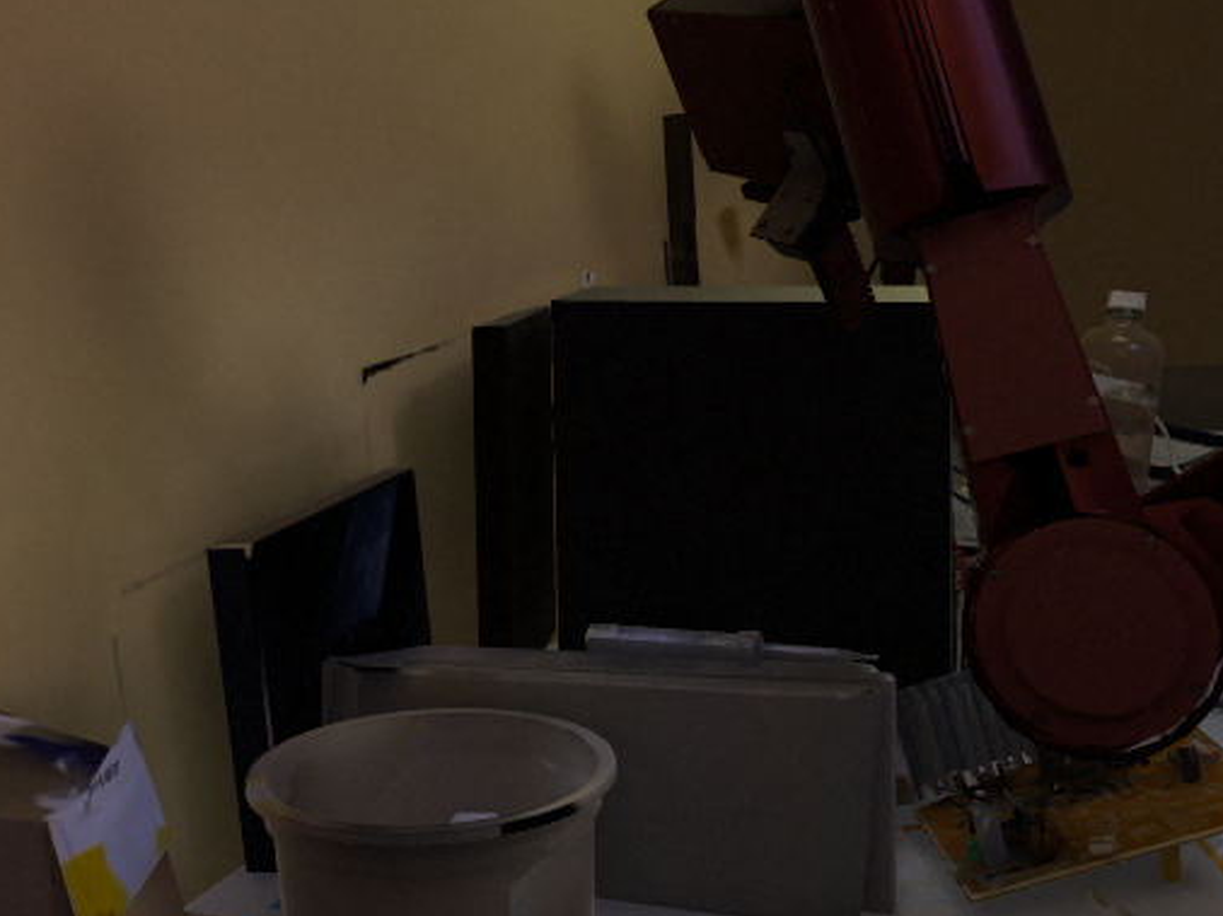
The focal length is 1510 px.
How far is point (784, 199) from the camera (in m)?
0.63
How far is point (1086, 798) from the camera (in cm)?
66.9
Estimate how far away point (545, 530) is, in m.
1.00
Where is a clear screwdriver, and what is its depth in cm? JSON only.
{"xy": [617, 646], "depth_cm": 71.7}
